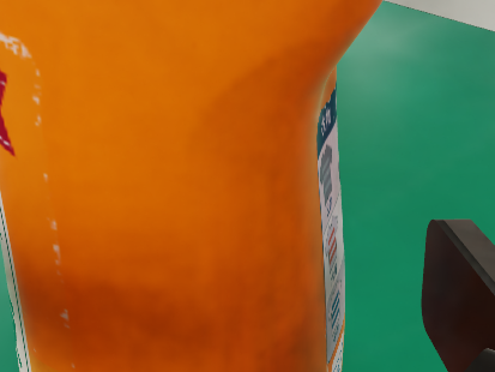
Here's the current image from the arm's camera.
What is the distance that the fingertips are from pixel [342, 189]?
44.4cm

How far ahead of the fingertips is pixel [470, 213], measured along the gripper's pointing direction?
37.7cm

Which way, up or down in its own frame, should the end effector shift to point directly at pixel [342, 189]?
down

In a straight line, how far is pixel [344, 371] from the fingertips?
31.1cm

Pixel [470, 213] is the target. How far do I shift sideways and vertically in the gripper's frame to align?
19.3cm right and 14.3cm down

